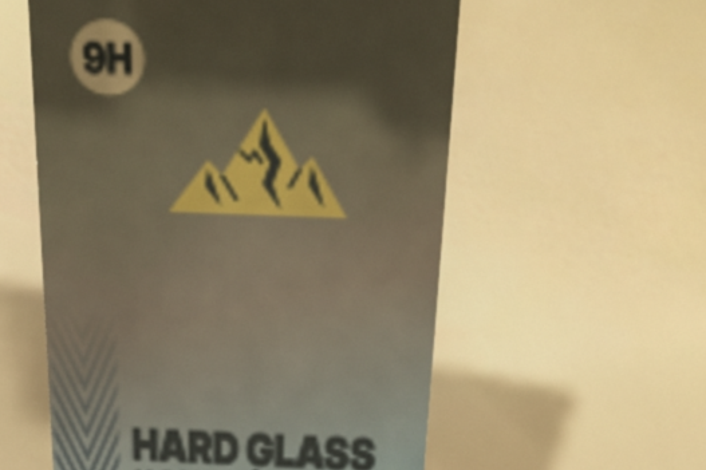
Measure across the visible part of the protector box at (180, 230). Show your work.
Physical size ~ 9.2 cm
Edges: (40, 228), (441, 236)
Apparent size = sqrt((441 - 40)**2 + (236 - 228)**2) = 401 px
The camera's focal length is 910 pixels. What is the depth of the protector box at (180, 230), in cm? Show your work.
Distance = focal length * physical size / apparent size = 910 * 9.2 / 401 = 20.9 cm
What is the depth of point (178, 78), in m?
0.199
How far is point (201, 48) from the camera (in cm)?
19.7
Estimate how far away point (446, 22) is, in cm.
19.3
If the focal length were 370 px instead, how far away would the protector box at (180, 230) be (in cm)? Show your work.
Distance = focal length * physical size / apparent size = 370 * 9.2 / 401 = 8.5 cm
